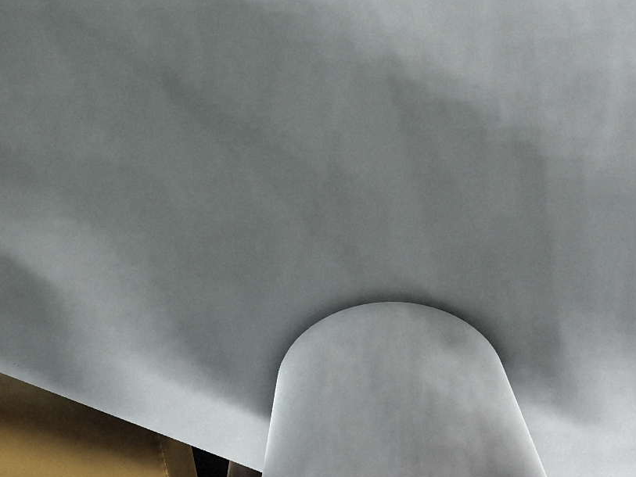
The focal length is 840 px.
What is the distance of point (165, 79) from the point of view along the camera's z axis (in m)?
0.109

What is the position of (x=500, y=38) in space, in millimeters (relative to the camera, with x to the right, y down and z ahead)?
(23, -25, 104)

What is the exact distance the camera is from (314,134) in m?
0.112

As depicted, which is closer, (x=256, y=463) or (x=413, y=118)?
(x=413, y=118)

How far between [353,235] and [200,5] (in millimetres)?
38

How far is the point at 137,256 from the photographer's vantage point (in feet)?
0.404

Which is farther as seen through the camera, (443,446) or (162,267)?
(162,267)

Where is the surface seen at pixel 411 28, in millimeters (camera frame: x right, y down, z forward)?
(12, -26, 104)

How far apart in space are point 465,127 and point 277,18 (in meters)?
0.028

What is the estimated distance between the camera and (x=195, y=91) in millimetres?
109

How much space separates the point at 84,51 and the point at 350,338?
5.2 centimetres

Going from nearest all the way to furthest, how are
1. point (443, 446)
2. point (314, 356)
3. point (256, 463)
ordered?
point (443, 446), point (314, 356), point (256, 463)

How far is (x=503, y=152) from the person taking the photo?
11.2cm

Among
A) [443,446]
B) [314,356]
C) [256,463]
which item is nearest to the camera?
[443,446]

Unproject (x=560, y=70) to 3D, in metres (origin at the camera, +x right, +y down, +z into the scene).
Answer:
(0.031, -0.021, 0.106)

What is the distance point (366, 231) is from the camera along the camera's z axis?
12.0cm

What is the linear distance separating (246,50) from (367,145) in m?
0.020

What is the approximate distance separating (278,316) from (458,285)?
0.091 feet

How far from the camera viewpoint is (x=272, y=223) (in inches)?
4.70

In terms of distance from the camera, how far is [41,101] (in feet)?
0.364

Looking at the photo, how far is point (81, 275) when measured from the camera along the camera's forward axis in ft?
0.410

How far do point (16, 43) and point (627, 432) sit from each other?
111 millimetres

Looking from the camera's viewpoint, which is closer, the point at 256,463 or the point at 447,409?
the point at 447,409
